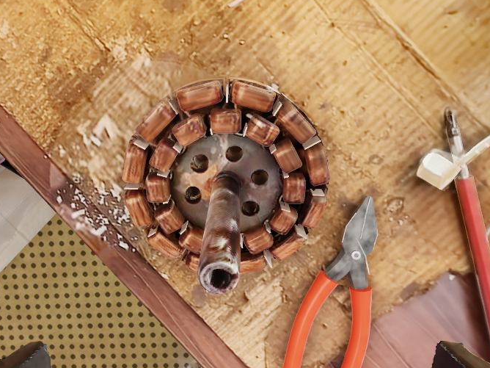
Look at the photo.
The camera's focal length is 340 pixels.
### What left-right shift would put the TCP in line with the long red screwdriver at (x=470, y=213)?
(1) left: 16.2 cm
(2) right: 16.2 cm
(2) right: 16.2 cm

### Needed: the hand-frame displacement taking the fingertips to the small cream block at (x=430, y=164).
(1) left: 13.1 cm, up: 0.0 cm and forward: 16.1 cm
(2) right: 13.1 cm, up: 0.0 cm and forward: 16.1 cm
(2) right: 13.1 cm, up: 0.0 cm and forward: 16.1 cm

### how much further forward from the fingertips to the long red screwdriver at (x=470, y=213)
(1) 56.1 cm
(2) 15.4 cm
(3) 23.7 cm
(4) 36.5 cm
(2) 15.4 cm

### How far across, left or right, is the orange handled wire cutters at (x=363, y=219) from the jaws?
(1) left: 8.9 cm
(2) right: 8.9 cm
(2) right: 8.9 cm

### Say whether the arm needs to shift left or right to align with the copper wound motor stator at (x=189, y=112).
(1) left
(2) right
(1) left

### Looking down the gripper's axis, how far ahead of the tips is the orange handled wire cutters at (x=363, y=219)?
(1) 23.7 cm
(2) 15.7 cm
(3) 10.4 cm
(4) 35.8 cm
(2) 15.7 cm

